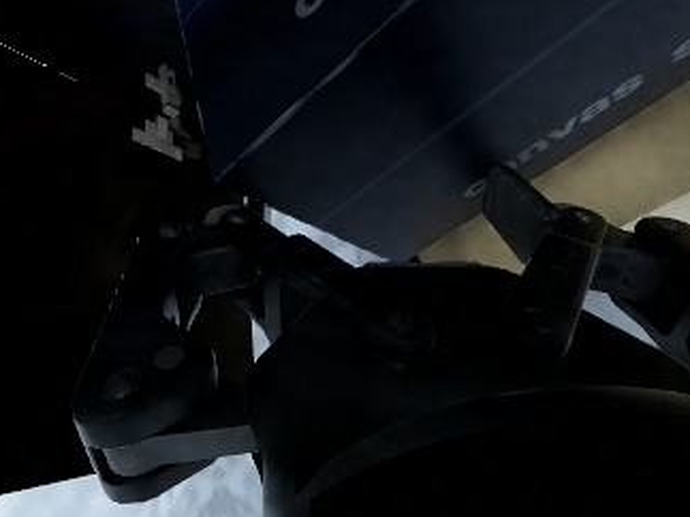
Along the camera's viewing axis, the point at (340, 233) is 16 cm out.
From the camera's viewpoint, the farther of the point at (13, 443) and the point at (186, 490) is the point at (186, 490).
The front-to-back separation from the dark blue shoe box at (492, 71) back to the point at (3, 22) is 15 cm.
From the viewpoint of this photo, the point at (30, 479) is 25 cm away.
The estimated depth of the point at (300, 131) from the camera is 11 cm.
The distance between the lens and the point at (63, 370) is 27 cm.
